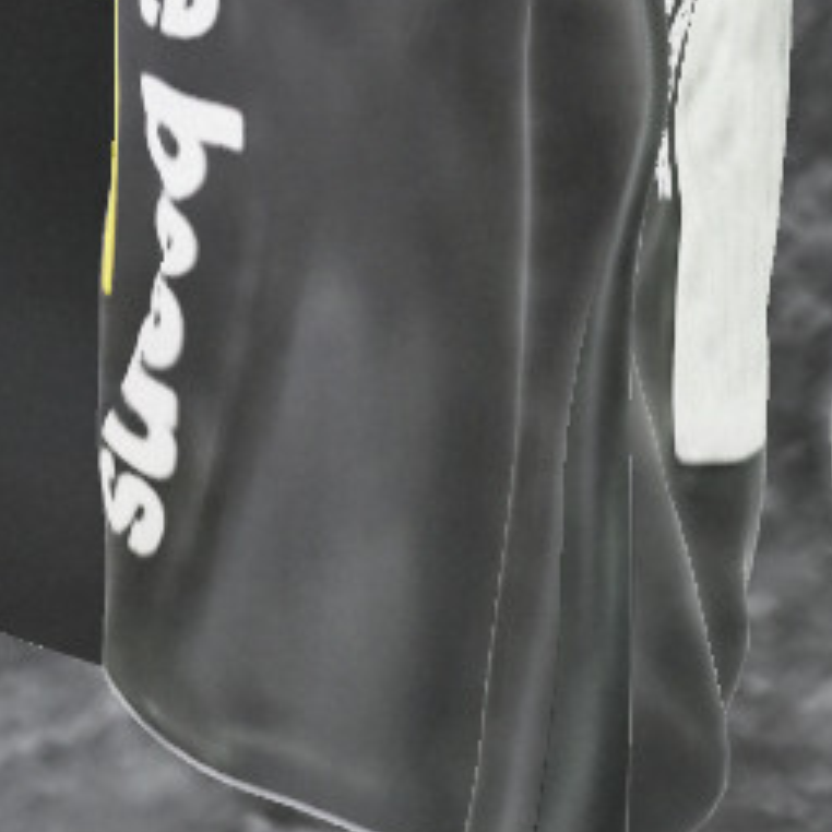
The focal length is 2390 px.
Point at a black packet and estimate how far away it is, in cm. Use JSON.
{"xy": [506, 656], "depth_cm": 15.7}
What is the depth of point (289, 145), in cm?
20.9
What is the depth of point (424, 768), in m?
0.20
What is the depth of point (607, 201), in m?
0.15
